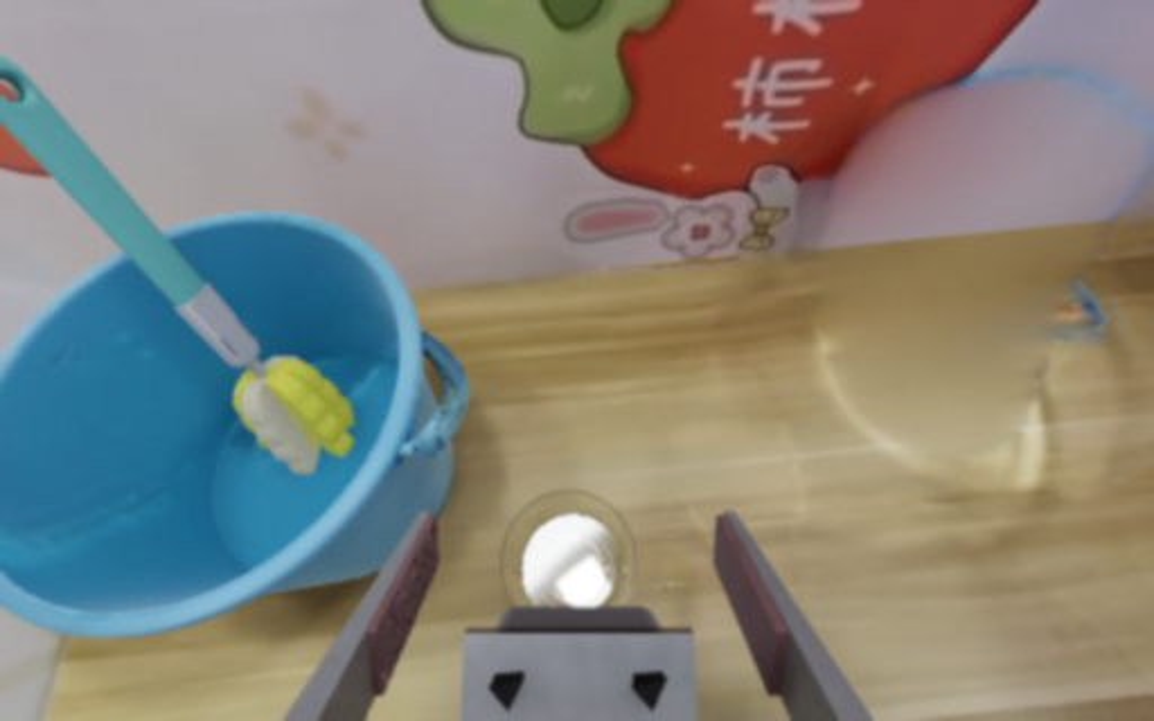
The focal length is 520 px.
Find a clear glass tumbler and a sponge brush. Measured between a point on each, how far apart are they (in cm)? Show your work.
Clear glass tumbler: at (591, 555), depth ~ 33.2 cm
Sponge brush: at (303, 404), depth ~ 32.3 cm
Difference across the image ~ 20.4 cm
Depth difference = 33.2 - 32.3 = 0.9 cm
Straight-line distance = sqrt(difference across the image**2 + depth difference**2) = sqrt(20.4**2 + 0.9**2) = 20.4 cm
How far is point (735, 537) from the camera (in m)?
0.161
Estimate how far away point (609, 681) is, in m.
0.060
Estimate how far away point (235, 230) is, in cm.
28.2
